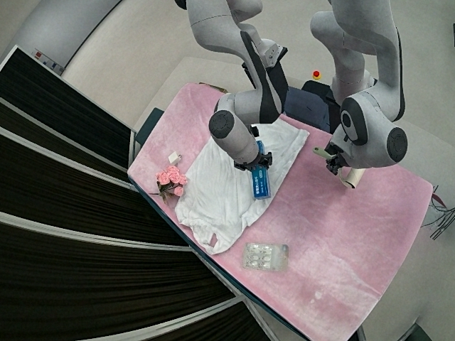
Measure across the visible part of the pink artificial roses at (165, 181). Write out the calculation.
Actual span: about 15.3 cm
Edges: (155, 175), (183, 193)
Apparent span = sqrt((183 - 155)^2 + (193 - 175)^2) = 33 px
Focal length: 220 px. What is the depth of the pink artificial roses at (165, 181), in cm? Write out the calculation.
Distance from the camera = focal length * actual span / apparent span = 220 * 15.3 / 33 = 102.0 cm
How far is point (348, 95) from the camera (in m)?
0.712
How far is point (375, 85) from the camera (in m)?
0.410
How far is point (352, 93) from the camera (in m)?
0.692
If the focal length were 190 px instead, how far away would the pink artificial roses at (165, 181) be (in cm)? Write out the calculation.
Distance from the camera = focal length * actual span / apparent span = 190 * 15.3 / 33 = 88.1 cm
